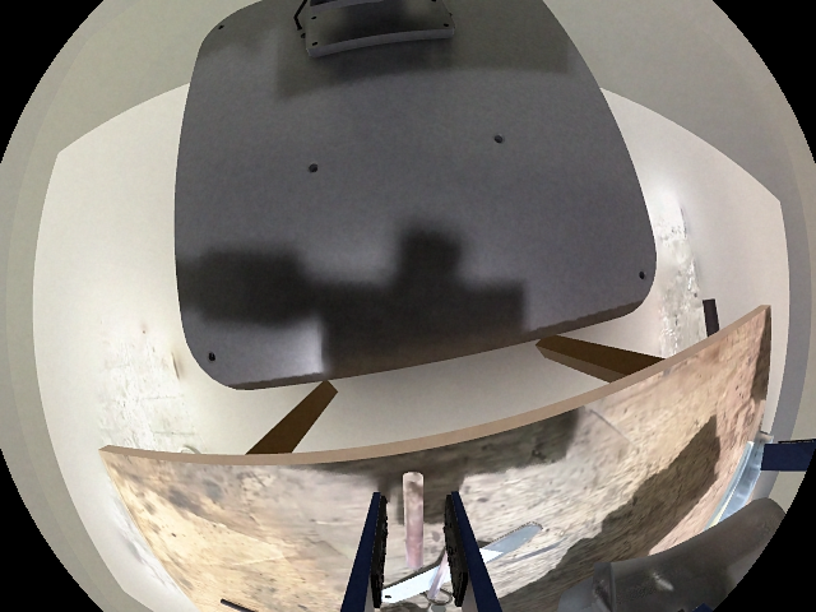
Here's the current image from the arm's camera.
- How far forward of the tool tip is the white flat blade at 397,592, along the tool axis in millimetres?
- The white flat blade at 397,592 lies ahead of the gripper tips, along the gripper axis, by 15 millimeters.
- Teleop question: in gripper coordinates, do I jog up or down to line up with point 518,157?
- To aim directly at point 518,157, the end effector must shift, in its own frame, up.
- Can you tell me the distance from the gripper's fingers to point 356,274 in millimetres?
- Measured from the fingertips, point 356,274 is 184 millimeters away.
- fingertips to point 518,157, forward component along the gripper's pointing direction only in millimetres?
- Only counting the approach direction, point 518,157 is forward of the fingertip plane by 126 millimeters.
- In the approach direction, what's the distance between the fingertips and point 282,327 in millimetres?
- Looking down the gripper's axis, the fingertips are behind point 282,327 by 126 millimeters.
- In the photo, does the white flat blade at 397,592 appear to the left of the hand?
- Yep
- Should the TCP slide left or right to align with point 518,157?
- To center on point 518,157, the arm must translate right.
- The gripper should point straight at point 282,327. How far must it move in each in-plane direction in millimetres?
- The in-plane displacement between the gripper axis and point 282,327 amounts to 114 millimeters to the left and 81 millimeters up.
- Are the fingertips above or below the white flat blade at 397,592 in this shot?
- The fingertips appear above the white flat blade at 397,592 in the shot.
